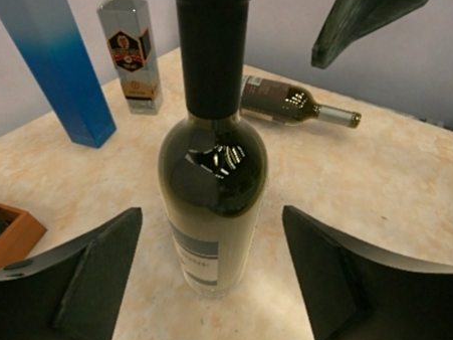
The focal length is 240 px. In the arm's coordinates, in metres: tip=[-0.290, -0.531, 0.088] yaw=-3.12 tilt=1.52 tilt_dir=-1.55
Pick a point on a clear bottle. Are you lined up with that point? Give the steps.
Clear bottle: pixel (133, 15)
Going straight down, the gripper lands at: (212, 286)
Error right in the image ~ -0.112 m
Error up in the image ~ 0.317 m
Image right, in the arm's axes = (cos(yaw), sin(yaw)) = (cos(-3.12), sin(-3.12)) = (-1.000, -0.022)
Image up, in the arm's axes = (-sin(yaw), cos(yaw)) = (0.022, -1.000)
Move = error right * image right + error up * image up = -0.112 * (-1.000, -0.022) + 0.317 * (0.022, -1.000) = (0.119, -0.315) m
New position = tip + move = (-0.290, -0.531) + (0.119, -0.315) = (-0.171, -0.846) m
Distance to move = sqrt(0.119**2 + (-0.315)**2) = 0.337 m
Lined up (within 0.02 m)? 0.337 >= 0.02, so no
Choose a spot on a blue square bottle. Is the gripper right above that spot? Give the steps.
Blue square bottle: pixel (51, 43)
Going straight down, the gripper lands at: (212, 286)
Error right in the image ~ -0.195 m
Error up in the image ~ 0.231 m
Image right, in the arm's axes = (cos(yaw), sin(yaw)) = (cos(-3.12), sin(-3.12)) = (-1.000, -0.022)
Image up, in the arm's axes = (-sin(yaw), cos(yaw)) = (0.022, -1.000)
Move = error right * image right + error up * image up = -0.195 * (-1.000, -0.022) + 0.231 * (0.022, -1.000) = (0.200, -0.227) m
New position = tip + move = (-0.290, -0.531) + (0.200, -0.227) = (-0.090, -0.758) m
Distance to move = sqrt(0.200**2 + (-0.227)**2) = 0.303 m
Lined up (within 0.02 m)? 0.303 >= 0.02, so no
